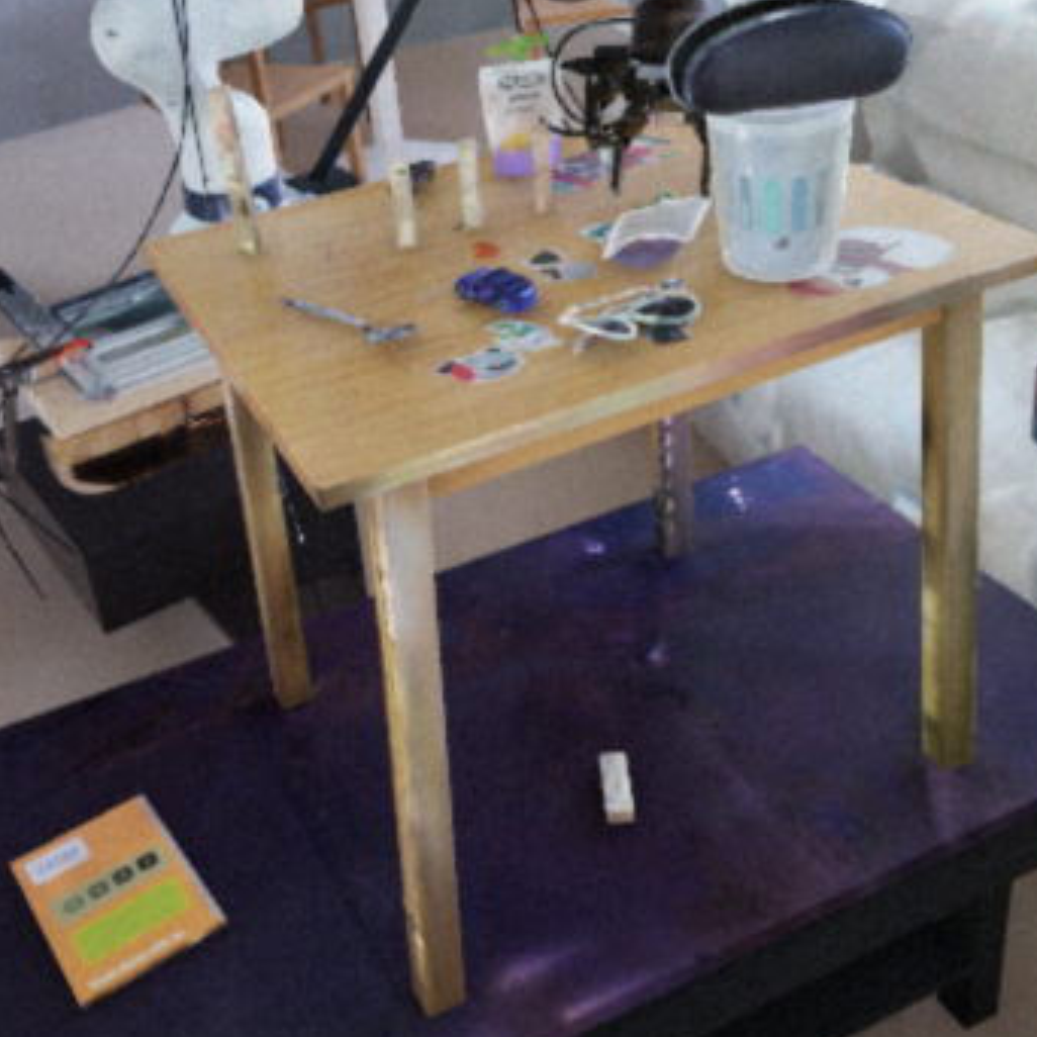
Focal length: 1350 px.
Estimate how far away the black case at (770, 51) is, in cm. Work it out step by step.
Physical span ≈ 16.6 cm
Opposite edges: (667, 65), (912, 34)
Span in pixels = √((912 - 667)² + (65 - 34)²) = 247 px
Distance = focal length · physical span / span in pixels = 1350 · 16.6 / 247 = 90.7 cm
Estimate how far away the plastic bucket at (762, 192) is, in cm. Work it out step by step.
Physical span ≈ 9.4 cm
Opposite edges: (715, 201), (845, 187)
Span in pixels = √((845 - 715)² + (201 - 187)²) = 131 px
Distance = focal length · physical span / span in pixels = 1350 · 9.4 / 131 = 96.9 cm
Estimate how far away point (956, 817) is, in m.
1.22
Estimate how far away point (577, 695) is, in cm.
142.2
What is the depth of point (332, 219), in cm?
125.8
